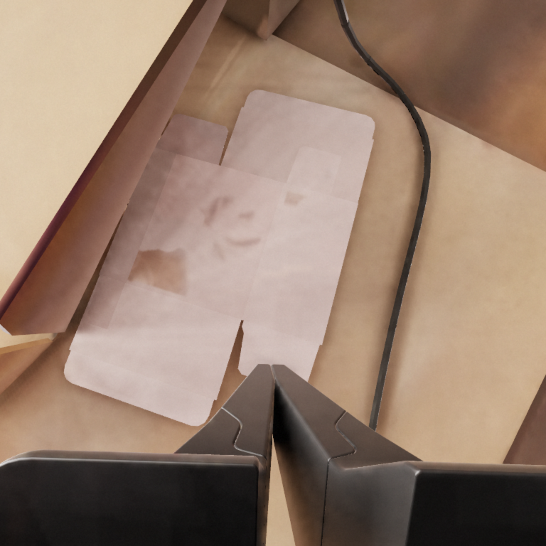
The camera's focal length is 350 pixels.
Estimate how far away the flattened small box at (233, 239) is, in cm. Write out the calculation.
True size ~ 19.5 cm
Opposite edges: (170, 417), (285, 95)
Apparent size = sqrt((285 - 170)**2 + (417 - 95)**2) = 342 px
Depth = focal length * true size / apparent size = 350 * 19.5 / 342 = 20.0 cm
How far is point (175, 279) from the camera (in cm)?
18.8
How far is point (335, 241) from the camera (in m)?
0.190
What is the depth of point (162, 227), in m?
0.195
